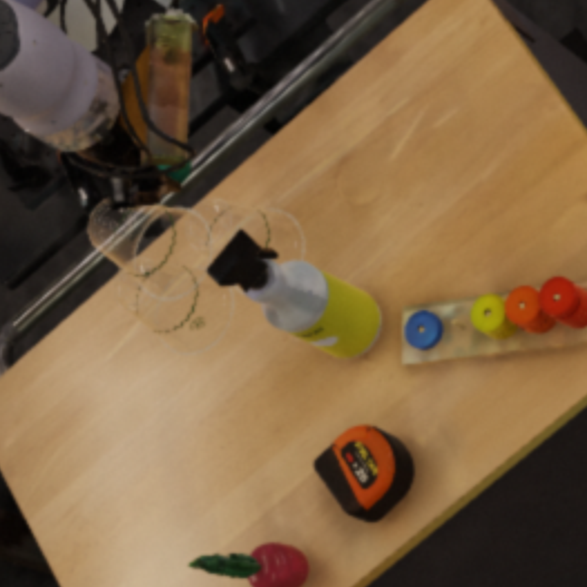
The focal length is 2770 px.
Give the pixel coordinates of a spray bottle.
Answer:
[320,320]

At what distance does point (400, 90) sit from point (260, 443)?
1.242ft

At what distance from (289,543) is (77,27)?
669mm

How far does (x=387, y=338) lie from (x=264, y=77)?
0.414m

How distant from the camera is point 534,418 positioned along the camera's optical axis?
8.497 feet

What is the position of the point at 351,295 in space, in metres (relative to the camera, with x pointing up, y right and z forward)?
(-0.002, 0.056, 2.652)

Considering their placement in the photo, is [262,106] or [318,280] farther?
[262,106]

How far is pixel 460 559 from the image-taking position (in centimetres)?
271.7

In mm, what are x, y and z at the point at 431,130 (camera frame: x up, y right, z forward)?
(161, 137, 2731)

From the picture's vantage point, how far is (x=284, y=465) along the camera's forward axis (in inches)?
107.02

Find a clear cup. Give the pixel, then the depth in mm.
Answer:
(141, 237), 2621 mm

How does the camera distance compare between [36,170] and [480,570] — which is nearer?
[480,570]

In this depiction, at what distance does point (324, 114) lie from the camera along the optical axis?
2802 millimetres

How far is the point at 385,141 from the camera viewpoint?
108.49 inches

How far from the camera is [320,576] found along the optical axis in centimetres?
266.5

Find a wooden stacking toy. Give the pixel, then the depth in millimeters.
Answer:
(472, 347), 2631 millimeters

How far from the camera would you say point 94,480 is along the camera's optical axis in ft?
9.287

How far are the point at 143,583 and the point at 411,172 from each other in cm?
48.9

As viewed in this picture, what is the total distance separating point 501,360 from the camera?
8.609 feet

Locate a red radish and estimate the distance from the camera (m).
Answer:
[268, 568], 2.635 m
